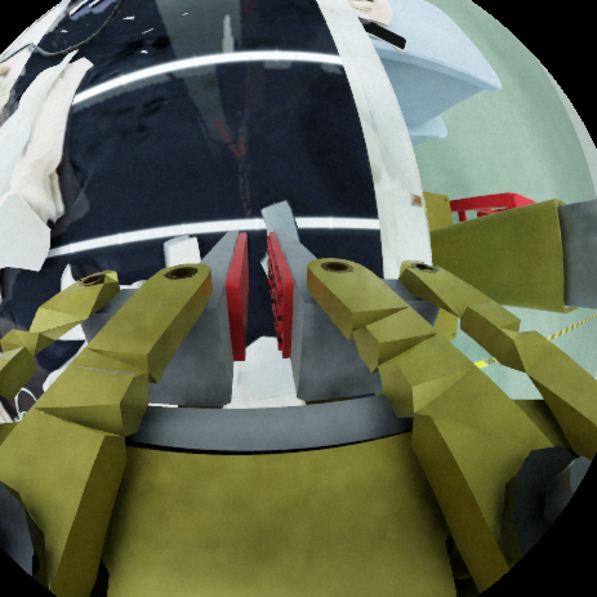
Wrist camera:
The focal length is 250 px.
Q: need to line up on the pale fabric cutout located at x=1, y=237, how much each way
1: left: 0.195 metres, down: 0.025 metres 2: right: 0.195 metres, down: 0.025 metres 3: left: 0.195 metres, up: 0.025 metres 4: right: 0.195 metres, up: 0.025 metres
A: 3: left: 0.195 metres, up: 0.025 metres
Q: need to line up on the surface at x=218, y=62, how much each way
1: left: 0.030 metres, up: 0.142 metres 2: right: 0.030 metres, up: 0.142 metres 3: right: 0.030 metres, down: 0.142 metres 4: left: 0.030 metres, down: 0.142 metres
A: 1: left: 0.030 metres, up: 0.142 metres
Q: need to line up on the surface at x=283, y=173, how much each way
1: right: 0.017 metres, down: 0.038 metres 2: right: 0.017 metres, up: 0.038 metres
A: 2: right: 0.017 metres, up: 0.038 metres
Q: need to line up on the surface at x=357, y=185, how much each way
1: right: 0.067 metres, up: 0.034 metres 2: left: 0.067 metres, down: 0.034 metres 3: right: 0.067 metres, down: 0.034 metres 4: left: 0.067 metres, up: 0.034 metres
A: 1: right: 0.067 metres, up: 0.034 metres
